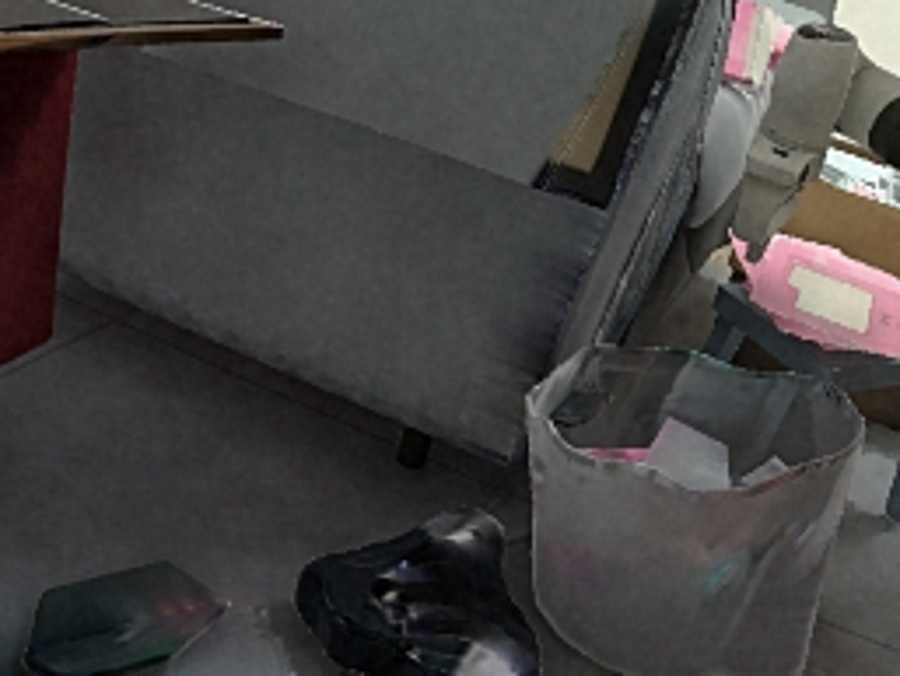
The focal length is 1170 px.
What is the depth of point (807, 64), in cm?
124.8
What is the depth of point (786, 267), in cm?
147.2
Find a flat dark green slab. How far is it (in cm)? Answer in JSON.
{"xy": [89, 614], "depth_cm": 102.8}
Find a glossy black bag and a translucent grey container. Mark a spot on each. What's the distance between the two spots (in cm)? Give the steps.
Glossy black bag: at (450, 618), depth ≈ 107.6 cm
Translucent grey container: at (740, 527), depth ≈ 105.4 cm
Difference in the image plane ≈ 28.6 cm
Depth difference = 107.6 - 105.4 = 2.2 cm
Straight-line distance = √(difference in the image plane² + depth difference²) = √(28.6² + 2.2²) = 28.7 cm
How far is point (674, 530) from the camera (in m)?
1.046
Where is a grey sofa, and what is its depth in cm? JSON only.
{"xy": [569, 29], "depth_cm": 100.6}
